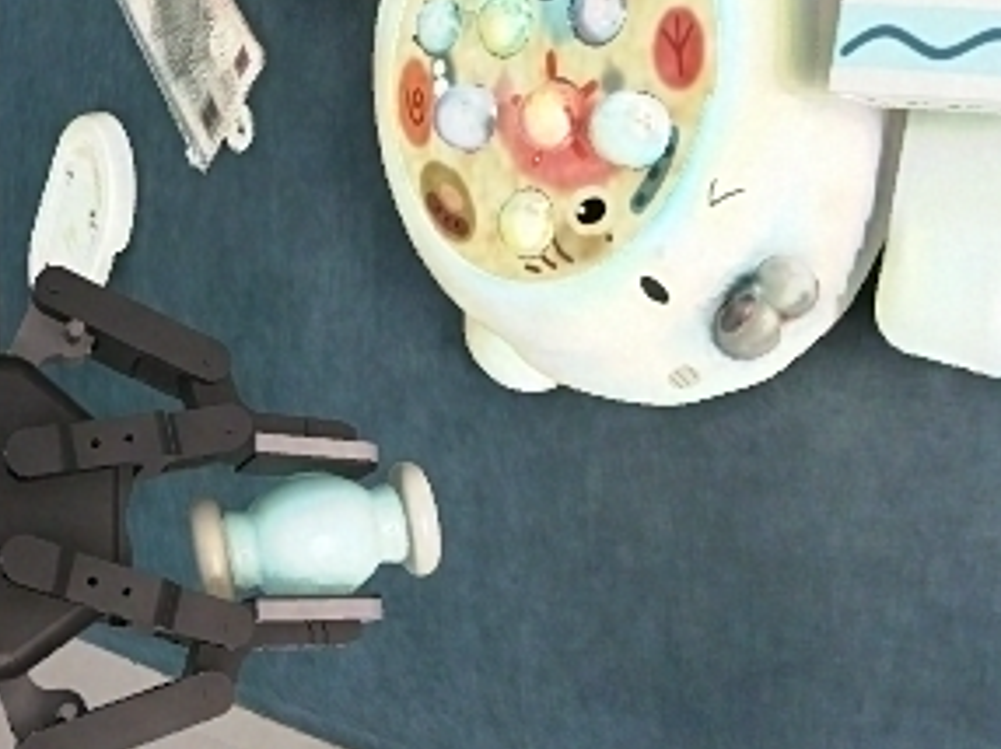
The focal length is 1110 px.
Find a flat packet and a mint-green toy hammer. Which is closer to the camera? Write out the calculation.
Flat packet: at (208, 68), depth ≈ 56.1 cm
Mint-green toy hammer: at (344, 544), depth ≈ 29.7 cm
Comparison: 29.7 < 56.1
Answer: mint-green toy hammer
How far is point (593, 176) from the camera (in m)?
0.35
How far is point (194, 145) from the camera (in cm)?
57.6
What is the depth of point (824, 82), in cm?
31.2
